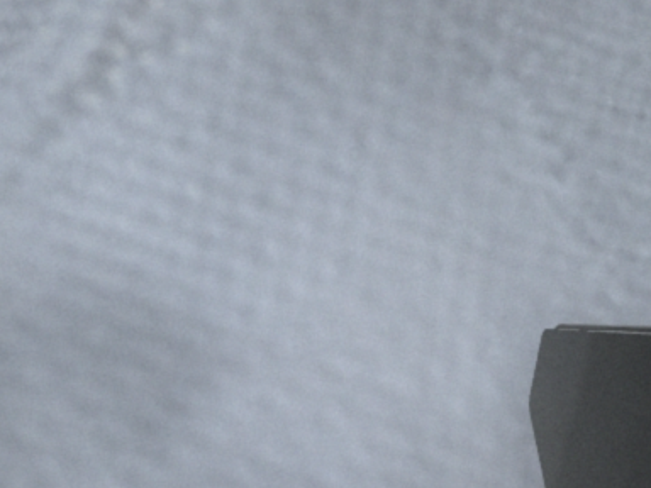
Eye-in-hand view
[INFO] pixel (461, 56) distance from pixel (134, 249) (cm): 5.6
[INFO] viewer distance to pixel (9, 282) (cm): 13.5
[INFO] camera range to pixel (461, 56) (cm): 14.2
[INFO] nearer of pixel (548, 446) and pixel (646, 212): pixel (548, 446)
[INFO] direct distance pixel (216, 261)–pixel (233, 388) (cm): 1.8
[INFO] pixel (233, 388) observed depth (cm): 13.1
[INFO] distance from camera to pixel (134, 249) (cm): 13.6
